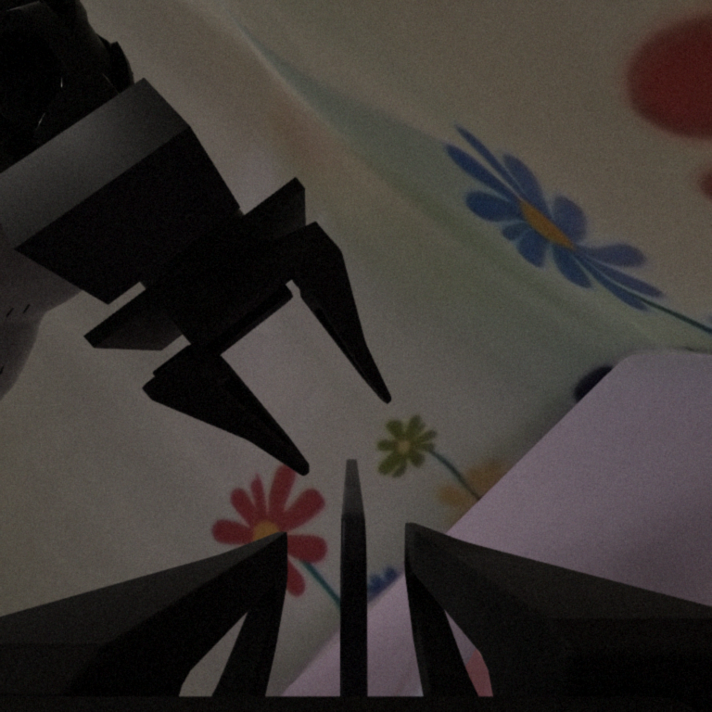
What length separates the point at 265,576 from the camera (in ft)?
0.266

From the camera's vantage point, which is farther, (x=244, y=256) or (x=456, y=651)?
(x=244, y=256)

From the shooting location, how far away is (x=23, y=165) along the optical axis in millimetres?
80

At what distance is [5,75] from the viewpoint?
142mm

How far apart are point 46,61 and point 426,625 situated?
0.227 meters

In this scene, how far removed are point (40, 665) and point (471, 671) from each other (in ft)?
0.920

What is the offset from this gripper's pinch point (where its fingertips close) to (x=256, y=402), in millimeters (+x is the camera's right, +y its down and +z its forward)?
(-48, -31, 86)

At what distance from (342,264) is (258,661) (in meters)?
0.129

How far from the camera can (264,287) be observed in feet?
0.488

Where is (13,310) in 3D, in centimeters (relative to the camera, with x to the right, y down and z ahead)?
(-21.5, -2.9, 23.5)

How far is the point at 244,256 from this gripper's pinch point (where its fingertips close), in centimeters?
11.4

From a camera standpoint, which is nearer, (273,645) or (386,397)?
(273,645)

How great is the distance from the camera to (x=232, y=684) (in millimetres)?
75

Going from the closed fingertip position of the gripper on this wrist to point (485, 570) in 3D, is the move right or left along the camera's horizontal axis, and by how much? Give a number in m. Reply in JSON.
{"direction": "right", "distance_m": 0.020}

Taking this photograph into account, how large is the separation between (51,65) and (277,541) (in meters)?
0.193

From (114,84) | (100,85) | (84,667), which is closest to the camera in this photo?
(84,667)

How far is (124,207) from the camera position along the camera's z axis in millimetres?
80

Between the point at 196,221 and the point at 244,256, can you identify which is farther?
the point at 244,256

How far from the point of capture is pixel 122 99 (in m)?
0.083

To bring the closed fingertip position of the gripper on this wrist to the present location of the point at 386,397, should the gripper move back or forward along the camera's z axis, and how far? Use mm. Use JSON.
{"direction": "forward", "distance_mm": 76}

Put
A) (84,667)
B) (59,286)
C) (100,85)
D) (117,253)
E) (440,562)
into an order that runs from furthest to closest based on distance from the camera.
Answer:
1. (59,286)
2. (100,85)
3. (117,253)
4. (440,562)
5. (84,667)

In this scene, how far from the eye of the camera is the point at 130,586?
5.2 cm

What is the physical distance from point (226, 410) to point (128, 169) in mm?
98

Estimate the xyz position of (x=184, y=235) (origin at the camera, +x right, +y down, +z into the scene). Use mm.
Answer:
(-43, -31, 94)

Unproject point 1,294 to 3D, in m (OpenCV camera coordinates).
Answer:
(-0.202, -0.035, 0.213)

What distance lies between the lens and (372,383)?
17.6cm
